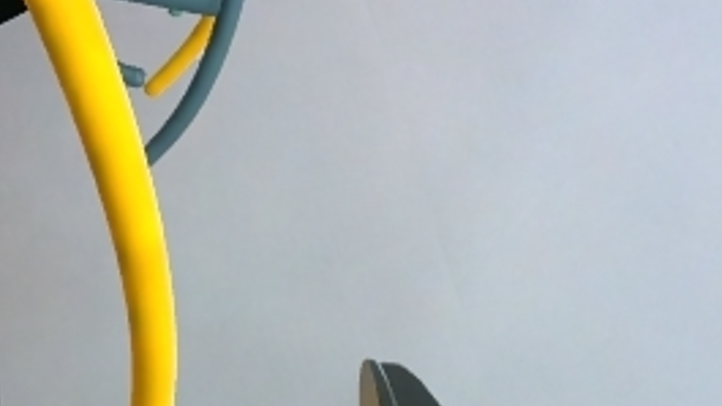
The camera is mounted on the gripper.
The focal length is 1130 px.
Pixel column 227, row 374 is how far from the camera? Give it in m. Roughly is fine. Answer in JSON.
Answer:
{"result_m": 0.72}
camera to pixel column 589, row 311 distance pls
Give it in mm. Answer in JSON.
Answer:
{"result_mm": 666}
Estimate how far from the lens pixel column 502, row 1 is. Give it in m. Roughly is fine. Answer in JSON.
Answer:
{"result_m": 0.62}
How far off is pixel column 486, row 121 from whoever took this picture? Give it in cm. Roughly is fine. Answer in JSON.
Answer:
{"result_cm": 64}
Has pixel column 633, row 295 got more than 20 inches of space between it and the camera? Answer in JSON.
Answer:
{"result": true}
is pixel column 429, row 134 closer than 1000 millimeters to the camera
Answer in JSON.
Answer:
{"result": true}
